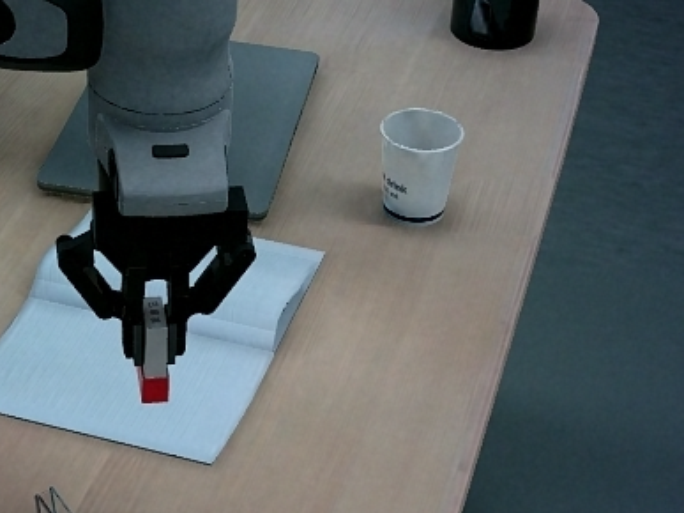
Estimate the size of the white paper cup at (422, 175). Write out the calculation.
Physical size ≈ 10.5 cm
Opposite edges: (422, 108), (422, 225)
Size in the image = 225 - 108 = 117 px
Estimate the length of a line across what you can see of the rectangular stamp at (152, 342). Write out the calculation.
Physical size ≈ 7.3 cm
Opposite edges: (152, 297), (152, 402)
Size in the image = 402 - 297 = 105 px
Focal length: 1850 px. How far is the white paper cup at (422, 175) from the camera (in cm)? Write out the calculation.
Depth = focal length * physical size / size in the image = 1850 * 10.5 / 117 = 166.0 cm
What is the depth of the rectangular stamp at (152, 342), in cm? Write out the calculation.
Depth = focal length * physical size / size in the image = 1850 * 7.3 / 105 = 128.6 cm
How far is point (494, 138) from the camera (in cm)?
177.8
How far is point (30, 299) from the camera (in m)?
1.544
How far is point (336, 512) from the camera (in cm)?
135.3
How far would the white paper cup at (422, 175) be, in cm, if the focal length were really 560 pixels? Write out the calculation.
Depth = focal length * physical size / size in the image = 560 * 10.5 / 117 = 50.3 cm
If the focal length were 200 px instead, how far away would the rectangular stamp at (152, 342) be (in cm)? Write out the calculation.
Depth = focal length * physical size / size in the image = 200 * 7.3 / 105 = 13.9 cm
